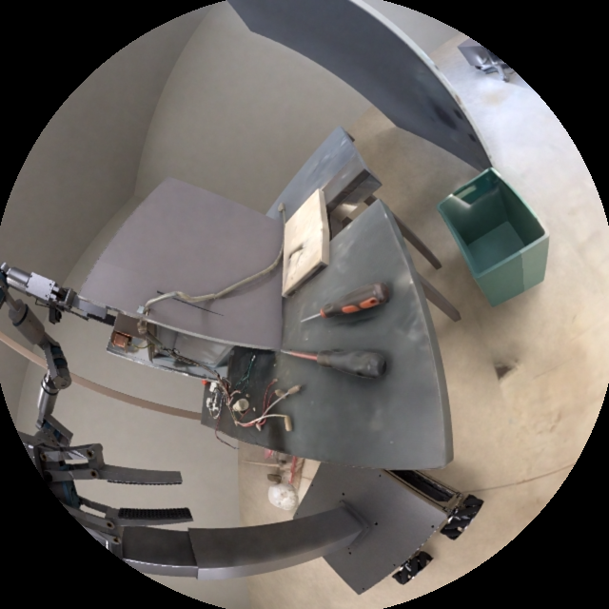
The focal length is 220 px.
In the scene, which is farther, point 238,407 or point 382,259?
point 238,407

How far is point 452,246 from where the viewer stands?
88.0cm

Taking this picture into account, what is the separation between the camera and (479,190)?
1.817 feet

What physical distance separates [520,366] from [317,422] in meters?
0.822

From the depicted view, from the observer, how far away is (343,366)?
184 mm

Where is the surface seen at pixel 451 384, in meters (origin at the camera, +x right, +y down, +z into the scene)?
(0.607, 0.332, 0.709)

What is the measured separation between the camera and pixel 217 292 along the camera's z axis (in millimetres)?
319

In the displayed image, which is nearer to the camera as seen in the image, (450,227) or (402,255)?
(402,255)

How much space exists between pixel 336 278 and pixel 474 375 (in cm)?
79.3

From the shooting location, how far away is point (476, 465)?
0.467m

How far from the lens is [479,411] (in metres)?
0.564

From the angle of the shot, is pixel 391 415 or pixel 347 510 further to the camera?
pixel 347 510

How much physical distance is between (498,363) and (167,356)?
3.525 ft

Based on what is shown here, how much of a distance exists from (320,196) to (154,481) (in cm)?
46.9

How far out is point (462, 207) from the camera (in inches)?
25.18

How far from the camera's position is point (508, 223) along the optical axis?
61.2 centimetres

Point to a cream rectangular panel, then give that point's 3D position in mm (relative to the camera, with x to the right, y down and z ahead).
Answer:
(298, 270), at (-10, -53, 336)

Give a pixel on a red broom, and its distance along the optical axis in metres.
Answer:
(297, 470), 1.204 metres

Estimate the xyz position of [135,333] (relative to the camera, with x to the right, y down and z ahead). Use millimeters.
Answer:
(-312, 54, 313)
